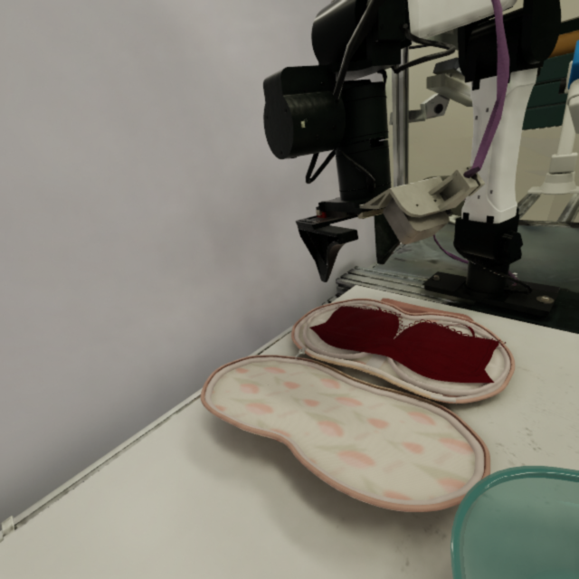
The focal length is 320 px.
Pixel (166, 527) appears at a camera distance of 12.3 in.
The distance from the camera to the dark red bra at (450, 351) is 17.6 in.
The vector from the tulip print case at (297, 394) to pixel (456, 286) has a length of 15.4 in.
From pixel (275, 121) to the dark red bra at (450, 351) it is 14.7 in.
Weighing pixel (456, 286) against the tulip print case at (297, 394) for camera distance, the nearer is the tulip print case at (297, 394).
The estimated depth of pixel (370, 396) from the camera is 16.2 in.
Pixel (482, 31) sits 16.1 in from the camera.
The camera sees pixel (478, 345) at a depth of 17.8 in.
